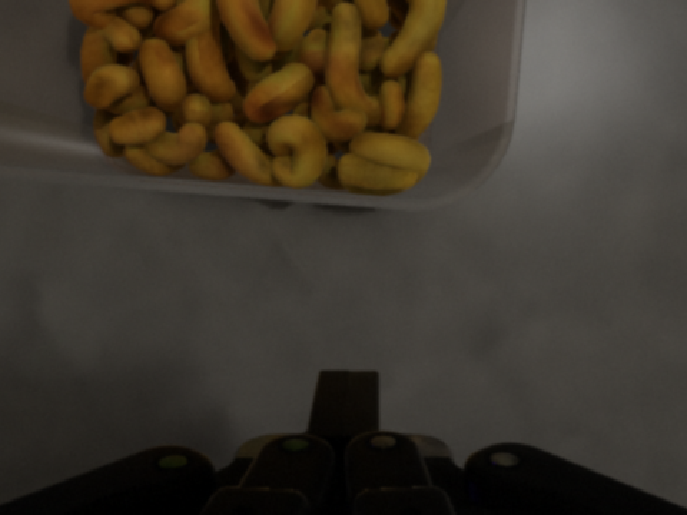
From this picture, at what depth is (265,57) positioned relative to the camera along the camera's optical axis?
282 mm

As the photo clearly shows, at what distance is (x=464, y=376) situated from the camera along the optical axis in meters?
0.342

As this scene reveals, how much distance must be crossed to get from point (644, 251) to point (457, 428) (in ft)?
0.389

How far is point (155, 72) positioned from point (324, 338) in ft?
0.441

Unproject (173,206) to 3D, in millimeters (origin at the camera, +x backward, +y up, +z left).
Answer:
(-338, 23, 75)

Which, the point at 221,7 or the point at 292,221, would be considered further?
the point at 292,221

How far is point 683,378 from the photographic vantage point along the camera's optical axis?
1.120 feet

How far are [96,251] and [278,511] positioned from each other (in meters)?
0.273

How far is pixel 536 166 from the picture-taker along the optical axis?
33.6 centimetres

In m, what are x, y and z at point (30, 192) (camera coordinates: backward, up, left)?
(-0.338, 0.029, 0.138)

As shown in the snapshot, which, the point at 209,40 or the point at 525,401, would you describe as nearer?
the point at 209,40

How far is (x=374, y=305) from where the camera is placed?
1.117 feet

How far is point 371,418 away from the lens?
134 mm

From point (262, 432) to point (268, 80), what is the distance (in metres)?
0.158

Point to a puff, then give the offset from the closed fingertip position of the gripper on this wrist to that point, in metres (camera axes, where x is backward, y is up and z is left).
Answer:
[304, 160], offset (-0.129, 0.072, 0.017)

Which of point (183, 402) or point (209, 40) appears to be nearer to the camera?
point (209, 40)

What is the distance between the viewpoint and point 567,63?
0.333m

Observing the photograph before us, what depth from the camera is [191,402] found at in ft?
1.128
